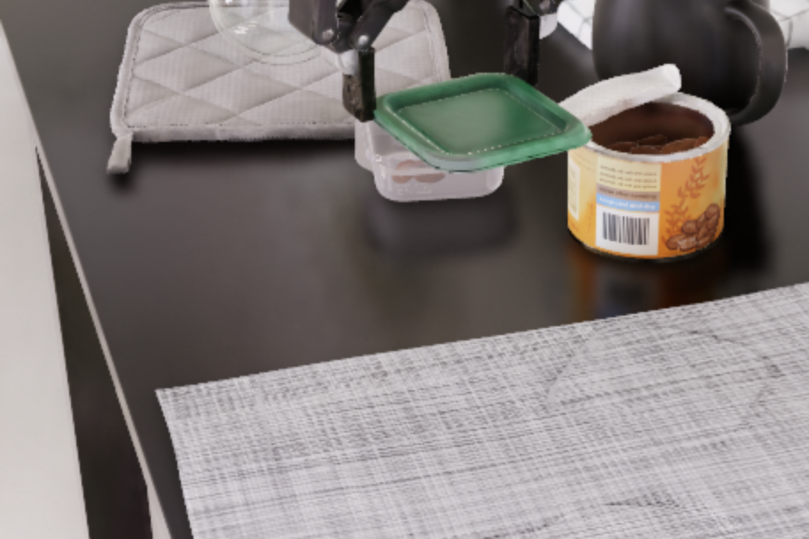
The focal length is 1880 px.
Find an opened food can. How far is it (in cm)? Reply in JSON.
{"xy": [682, 226], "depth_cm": 97.6}
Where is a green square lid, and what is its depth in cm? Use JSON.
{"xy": [486, 114], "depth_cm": 90.2}
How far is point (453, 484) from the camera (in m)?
0.812
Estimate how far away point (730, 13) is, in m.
1.057
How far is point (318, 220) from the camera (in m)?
1.030
